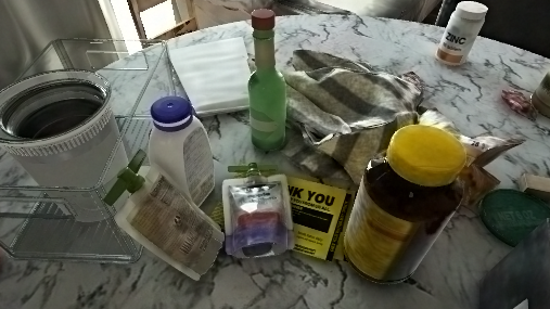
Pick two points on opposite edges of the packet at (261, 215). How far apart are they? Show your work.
Real size ≈ 7.8 cm
Edge pixels: (224, 218), (292, 214)
Size in the image = √((292 − 224)² + (218 − 214)²) = 68 px
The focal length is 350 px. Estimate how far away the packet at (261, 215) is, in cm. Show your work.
Depth = focal length × real size ÷ size in the image = 350 × 7.8 ÷ 68 = 40.1 cm
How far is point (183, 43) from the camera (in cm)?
69.4
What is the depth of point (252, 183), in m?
0.43
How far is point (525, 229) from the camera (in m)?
0.40
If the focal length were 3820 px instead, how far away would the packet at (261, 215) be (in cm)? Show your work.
Depth = focal length × real size ÷ size in the image = 3820 × 7.8 ÷ 68 = 438.2 cm
